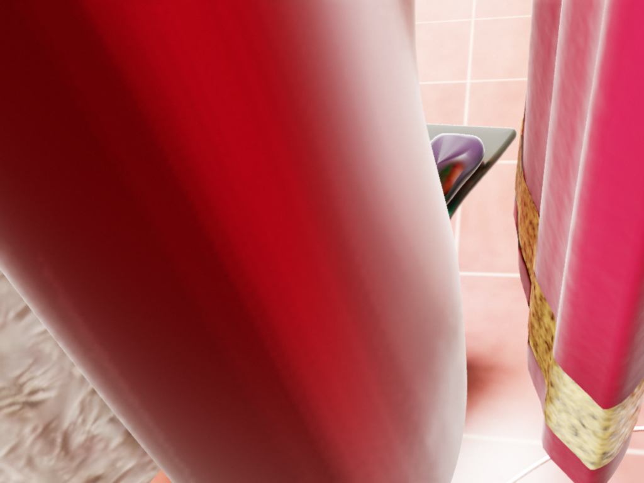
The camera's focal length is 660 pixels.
Is point [377, 160] set back farther from the camera than point [339, 24]? Write 1 for yes and 0 for no. -> 1
How far off is point [266, 227] from whoever took this picture? Report lengths in m. Number only. -> 0.326
Please tell me the depth of point [568, 26] as seen from the camera. Report lengths in m. Number only. -> 0.313
Does point [599, 462] fall at a range of less than 0.2 m from the camera? Write 1 for yes and 0 for no. -> 0
is point [591, 447] closer than 0.23 m to the camera
Write 1 for yes and 0 for no. -> 0
How far is point [599, 462] from point [568, 26]? Report lengths in m. Number only. -> 0.255
How far back from the lens is point [344, 326]? Report lengths in m. Number only. -> 0.395
In the actual world, point [266, 227] is how far from point [591, 447]? Report lengths in m. Number only. -> 0.237
